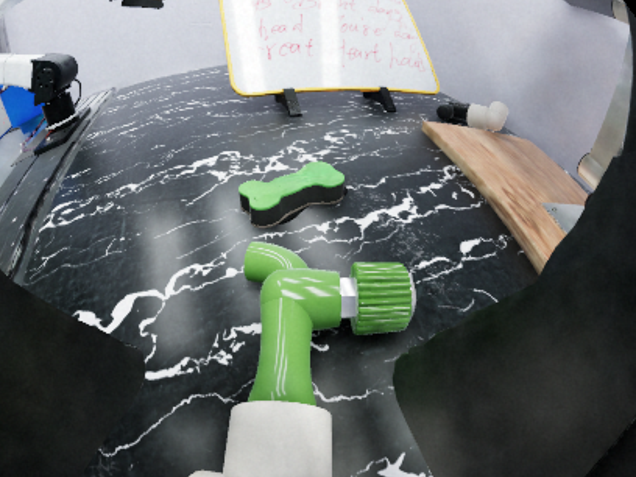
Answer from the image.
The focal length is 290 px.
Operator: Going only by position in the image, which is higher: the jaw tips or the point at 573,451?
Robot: The jaw tips are higher in the image.
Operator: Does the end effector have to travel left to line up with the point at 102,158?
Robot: yep
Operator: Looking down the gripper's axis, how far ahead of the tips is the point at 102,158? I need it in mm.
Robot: That'd be 225mm.
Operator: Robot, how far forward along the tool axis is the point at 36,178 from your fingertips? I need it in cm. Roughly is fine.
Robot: Roughly 21cm ahead of the tips.
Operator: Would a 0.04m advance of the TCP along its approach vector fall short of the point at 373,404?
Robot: nope
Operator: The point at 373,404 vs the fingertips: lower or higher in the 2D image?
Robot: The point at 373,404 is lower in the 2D image.
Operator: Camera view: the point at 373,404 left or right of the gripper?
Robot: Right!
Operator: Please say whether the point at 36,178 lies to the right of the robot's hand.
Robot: nope
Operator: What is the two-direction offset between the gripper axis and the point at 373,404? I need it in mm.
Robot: Move the gripper 47mm to the right and 44mm down.
